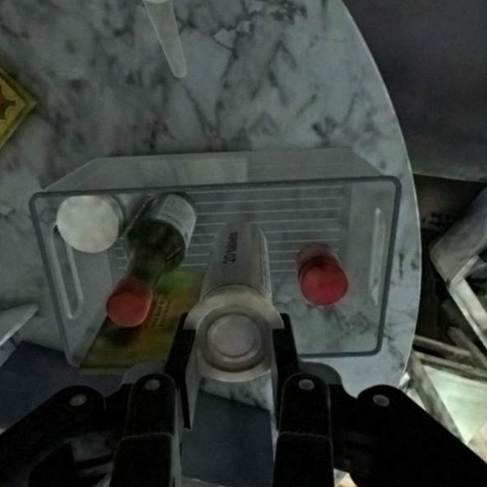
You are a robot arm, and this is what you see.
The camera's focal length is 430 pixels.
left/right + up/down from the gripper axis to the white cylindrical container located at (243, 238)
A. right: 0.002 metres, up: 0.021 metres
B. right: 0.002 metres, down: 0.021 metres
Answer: A. right: 0.002 metres, up: 0.021 metres
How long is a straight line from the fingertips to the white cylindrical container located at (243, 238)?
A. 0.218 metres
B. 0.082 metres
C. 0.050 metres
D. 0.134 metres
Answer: C. 0.050 metres
